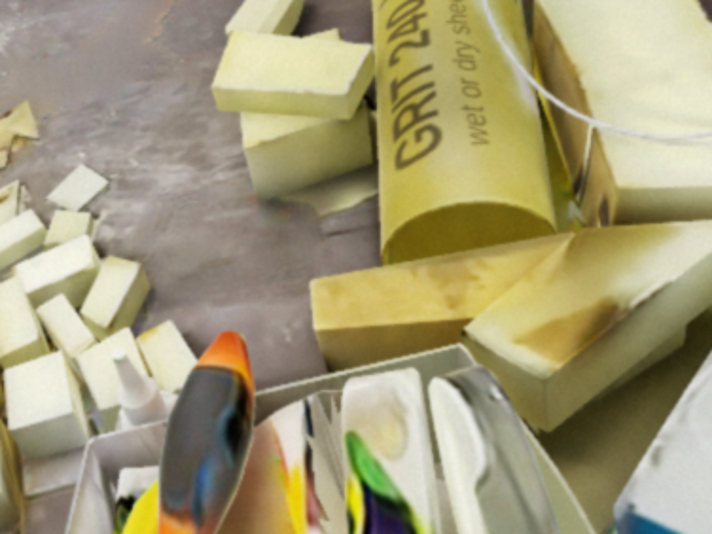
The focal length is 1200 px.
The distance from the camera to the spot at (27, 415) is 47.1 cm.
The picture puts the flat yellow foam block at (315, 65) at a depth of 54.1 cm.
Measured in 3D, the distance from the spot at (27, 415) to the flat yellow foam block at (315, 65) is 20.0 cm.
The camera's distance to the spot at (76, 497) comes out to 41.3 cm.
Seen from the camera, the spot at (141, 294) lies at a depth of 52.9 cm.
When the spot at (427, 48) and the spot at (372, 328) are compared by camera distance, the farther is the spot at (427, 48).
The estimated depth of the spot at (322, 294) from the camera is 46.3 cm.
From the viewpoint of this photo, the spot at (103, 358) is 48.4 cm away.
